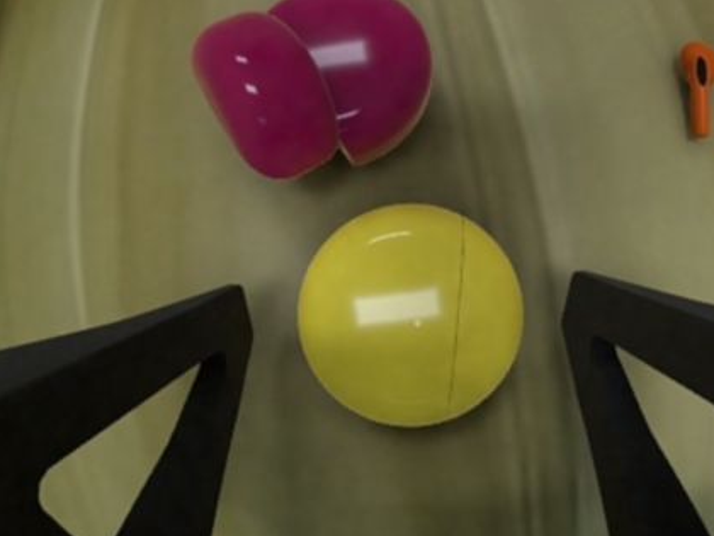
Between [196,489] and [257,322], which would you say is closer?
[196,489]

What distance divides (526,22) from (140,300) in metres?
0.143

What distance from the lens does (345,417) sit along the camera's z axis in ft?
0.345

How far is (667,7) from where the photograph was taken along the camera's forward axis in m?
0.093

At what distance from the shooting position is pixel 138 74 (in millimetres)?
116

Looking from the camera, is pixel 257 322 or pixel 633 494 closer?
pixel 633 494

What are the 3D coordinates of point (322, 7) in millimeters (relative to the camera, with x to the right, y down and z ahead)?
(-10, -60, 83)

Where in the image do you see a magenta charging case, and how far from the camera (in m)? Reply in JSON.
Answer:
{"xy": [303, 87], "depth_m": 0.072}

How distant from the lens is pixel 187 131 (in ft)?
0.369

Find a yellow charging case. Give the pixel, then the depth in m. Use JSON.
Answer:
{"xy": [439, 351], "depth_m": 0.079}

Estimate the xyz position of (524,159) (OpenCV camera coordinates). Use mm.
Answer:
(44, -28, 100)

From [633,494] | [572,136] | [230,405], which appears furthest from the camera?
[572,136]

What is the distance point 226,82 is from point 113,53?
9.1 centimetres

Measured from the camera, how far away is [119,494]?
114 millimetres

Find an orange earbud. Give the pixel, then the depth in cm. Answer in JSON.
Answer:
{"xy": [692, 63], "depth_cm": 8.2}

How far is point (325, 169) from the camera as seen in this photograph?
0.350ft

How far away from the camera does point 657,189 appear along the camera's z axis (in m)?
0.095

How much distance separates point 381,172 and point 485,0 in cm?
6.4

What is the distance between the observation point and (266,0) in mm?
111

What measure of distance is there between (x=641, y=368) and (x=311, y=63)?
0.115 m
